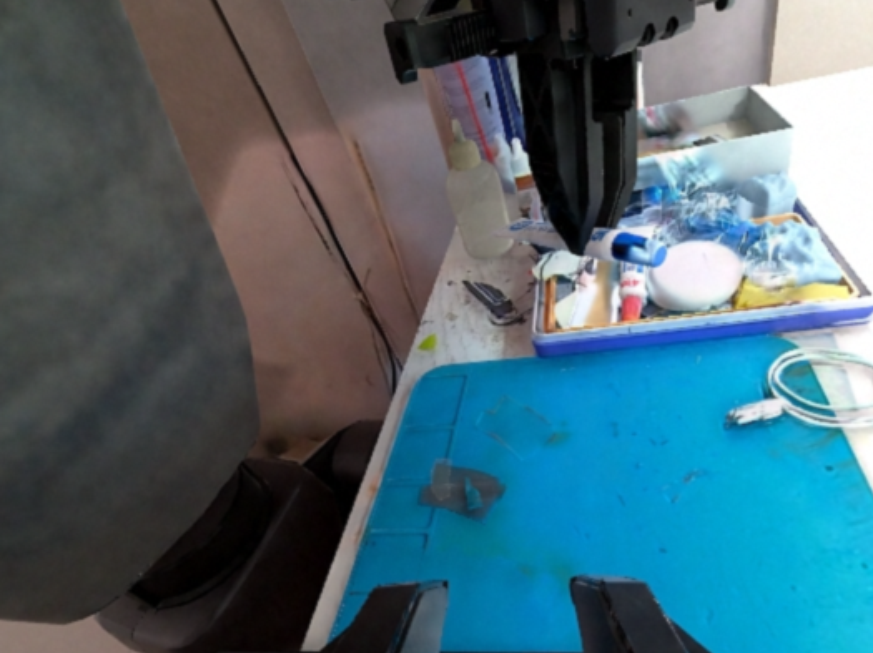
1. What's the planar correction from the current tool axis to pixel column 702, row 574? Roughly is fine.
Right: 7cm, down: 3cm.
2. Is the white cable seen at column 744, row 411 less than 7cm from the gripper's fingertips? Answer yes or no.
No.
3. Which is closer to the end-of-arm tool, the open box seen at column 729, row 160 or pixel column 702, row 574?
Pixel column 702, row 574.
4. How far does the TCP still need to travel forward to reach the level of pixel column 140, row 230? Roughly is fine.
10cm.
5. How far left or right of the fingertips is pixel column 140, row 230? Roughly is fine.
Left: 15cm.
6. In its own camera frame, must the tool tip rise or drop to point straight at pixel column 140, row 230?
Up.
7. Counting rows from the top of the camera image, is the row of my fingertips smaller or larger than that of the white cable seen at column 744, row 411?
Larger.
